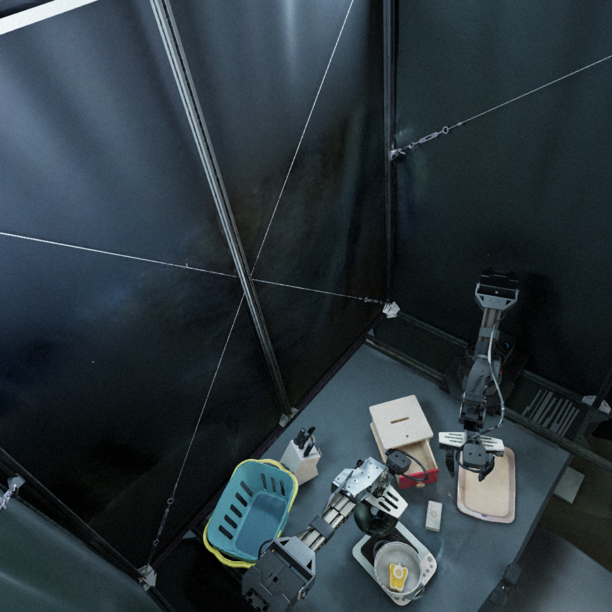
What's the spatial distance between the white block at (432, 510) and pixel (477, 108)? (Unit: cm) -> approximately 105.2 cm
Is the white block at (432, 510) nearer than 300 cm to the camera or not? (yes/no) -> yes
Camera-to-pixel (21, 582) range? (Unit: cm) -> approximately 55.4 cm
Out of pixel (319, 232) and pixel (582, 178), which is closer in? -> pixel (582, 178)
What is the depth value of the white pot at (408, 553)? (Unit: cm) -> approximately 118.4 cm
